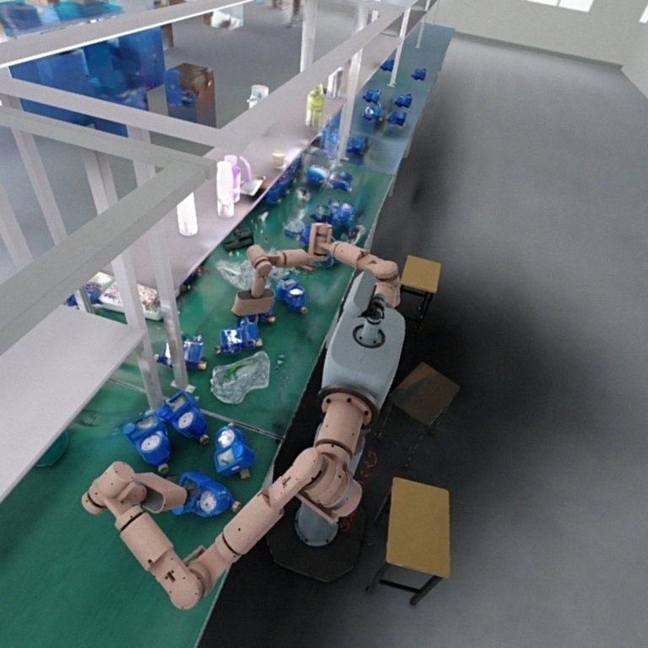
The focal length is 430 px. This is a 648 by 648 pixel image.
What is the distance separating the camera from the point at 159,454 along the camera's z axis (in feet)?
4.484

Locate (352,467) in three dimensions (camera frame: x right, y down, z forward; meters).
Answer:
(0.101, 0.514, 1.537)

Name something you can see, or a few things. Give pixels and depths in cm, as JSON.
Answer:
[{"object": "stool", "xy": [418, 524], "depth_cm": 170.3}, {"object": "blue water meter", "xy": [145, 437], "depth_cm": 138.8}]

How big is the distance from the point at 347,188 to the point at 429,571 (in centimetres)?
228.5

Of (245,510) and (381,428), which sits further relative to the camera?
(381,428)

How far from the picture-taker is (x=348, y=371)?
107.3 cm

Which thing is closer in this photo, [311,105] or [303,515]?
[303,515]

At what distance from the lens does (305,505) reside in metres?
1.836

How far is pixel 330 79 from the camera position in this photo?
9.212 ft

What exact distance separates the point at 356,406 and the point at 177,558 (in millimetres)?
512

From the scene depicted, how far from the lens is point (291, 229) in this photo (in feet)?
8.260

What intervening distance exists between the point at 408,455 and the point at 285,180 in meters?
1.824

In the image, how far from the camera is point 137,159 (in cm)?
85.1

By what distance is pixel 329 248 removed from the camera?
1631mm

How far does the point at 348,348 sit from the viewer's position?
3.691 ft

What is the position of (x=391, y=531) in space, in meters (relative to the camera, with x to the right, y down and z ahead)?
(0.261, 0.808, 1.669)

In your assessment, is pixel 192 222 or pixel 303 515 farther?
pixel 303 515

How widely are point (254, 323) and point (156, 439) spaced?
0.596 metres
